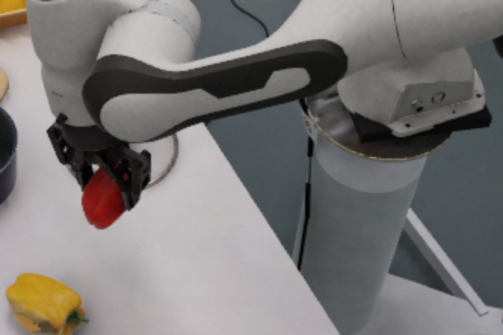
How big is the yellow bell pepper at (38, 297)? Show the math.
Physical size ≈ 9.7 cm
Opposite edges: (18, 277), (72, 331)
Apparent size = sqrt((72 - 18)^2 + (331 - 277)^2) = 76 px
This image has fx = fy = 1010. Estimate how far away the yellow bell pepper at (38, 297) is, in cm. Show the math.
Distance = focal length * physical size / apparent size = 1010 * 9.7 / 76 = 128.9 cm
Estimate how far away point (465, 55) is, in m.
1.521
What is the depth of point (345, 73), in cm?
95.4
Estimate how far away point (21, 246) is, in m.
1.383
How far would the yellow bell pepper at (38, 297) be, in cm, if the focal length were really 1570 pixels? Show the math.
Distance = focal length * physical size / apparent size = 1570 * 9.7 / 76 = 200.4 cm
